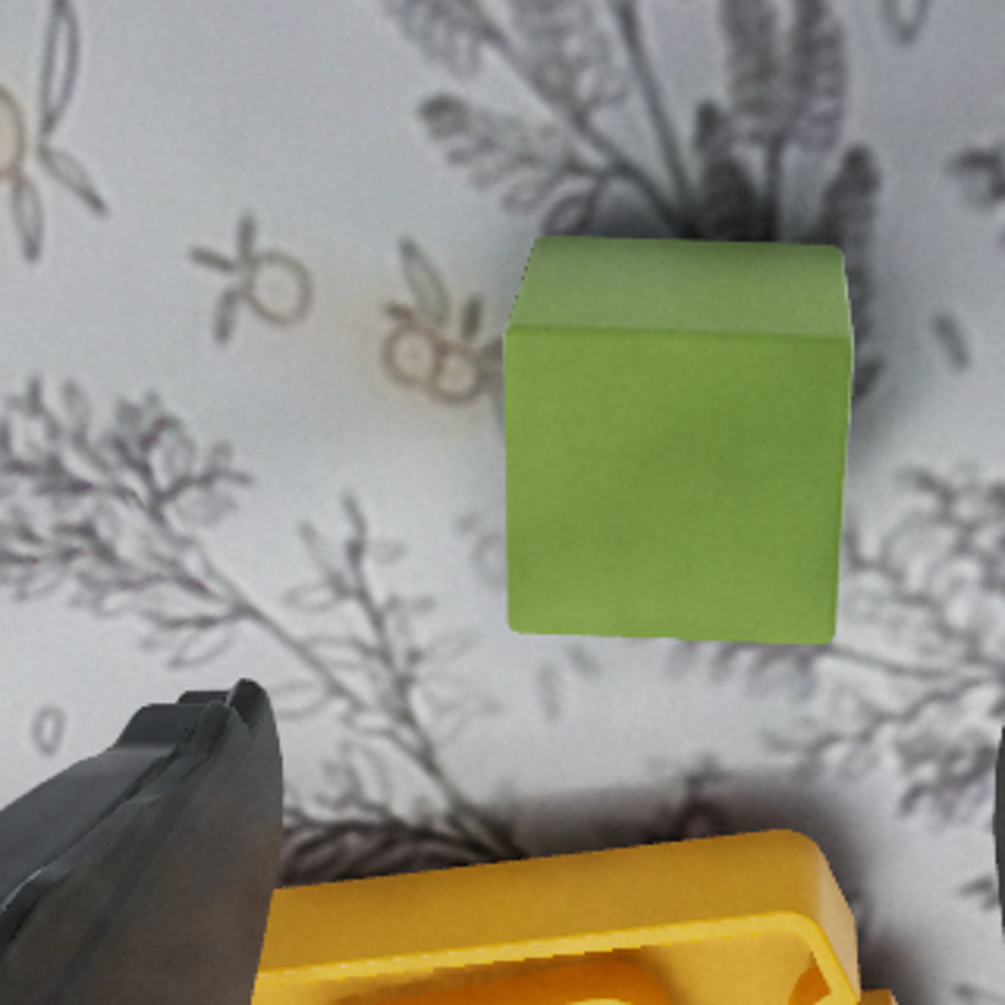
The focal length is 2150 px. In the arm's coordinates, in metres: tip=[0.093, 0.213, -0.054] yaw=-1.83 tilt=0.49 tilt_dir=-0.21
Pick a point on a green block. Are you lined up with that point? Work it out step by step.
Green block: at (686, 491)
Going straight down, the gripper lands at: (643, 514)
Offset right in the image ≈ 0.004 m
Offset up in the image ≈ 0.002 m
Image right, in the arm's axes = (cos(yaw), sin(yaw)) = (cos(-1.83), sin(-1.83)) = (-0.256, -0.967)
Image up, in the arm's axes = (-sin(yaw), cos(yaw)) = (0.967, -0.256)
Move = offset right * image right + offset up * image up = 0.004 * (-0.256, -0.967) + 0.002 * (0.967, -0.256) = (0.001, -0.004) m
New position = tip + move = (0.093, 0.213) + (0.001, -0.004) = (0.094, 0.209) m
Length of the move = sqrt(0.001^2 + (-0.004)^2) = 0.004 m
Lined up (within 0.02 m)? 0.004 < 0.02, so yes
